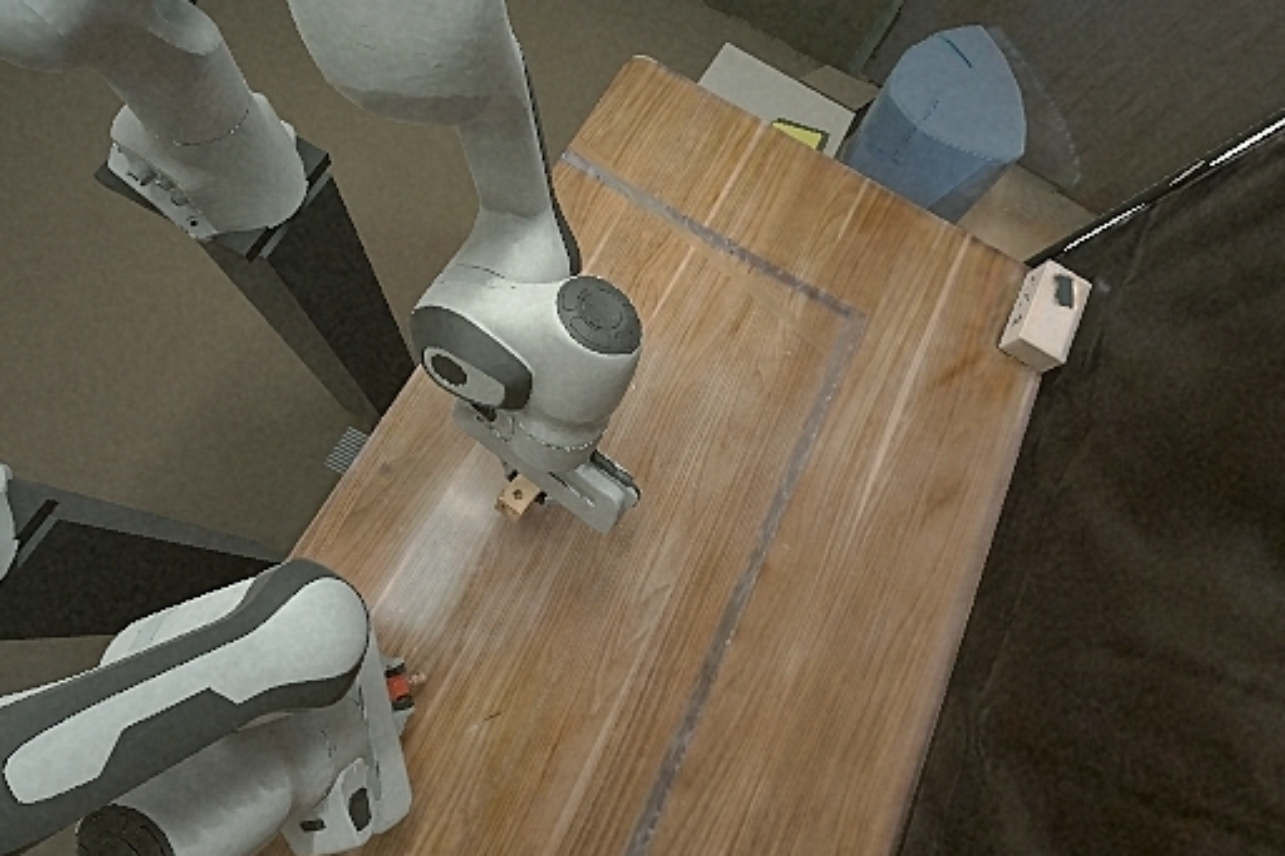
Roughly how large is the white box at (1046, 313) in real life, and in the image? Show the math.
Physical span: about 14.8 cm
Edges: (1026, 366), (1064, 268)
Span in the image = sqrt((1064 - 1026)^2 + (366 - 268)^2) = 105 px
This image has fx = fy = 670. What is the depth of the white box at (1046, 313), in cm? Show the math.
Depth = focal length * physical span / span in the image = 670 * 14.8 / 105 = 94.4 cm
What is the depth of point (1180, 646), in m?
0.567
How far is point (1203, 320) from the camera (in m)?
0.754
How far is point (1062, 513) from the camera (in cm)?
79.0
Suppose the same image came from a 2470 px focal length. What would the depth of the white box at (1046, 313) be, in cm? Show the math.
Depth = focal length * physical span / span in the image = 2470 * 14.8 / 105 = 348.2 cm
